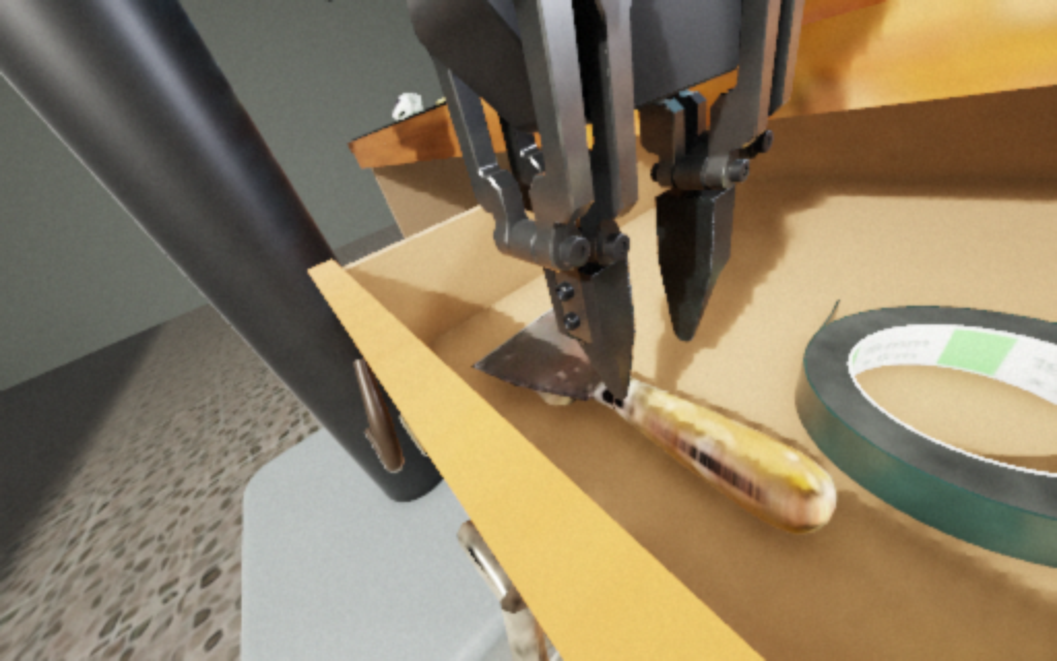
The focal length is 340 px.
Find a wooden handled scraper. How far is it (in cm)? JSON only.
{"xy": [746, 455], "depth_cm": 11.8}
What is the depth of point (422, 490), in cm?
53.5
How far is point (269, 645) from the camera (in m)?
0.426
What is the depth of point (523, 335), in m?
0.224
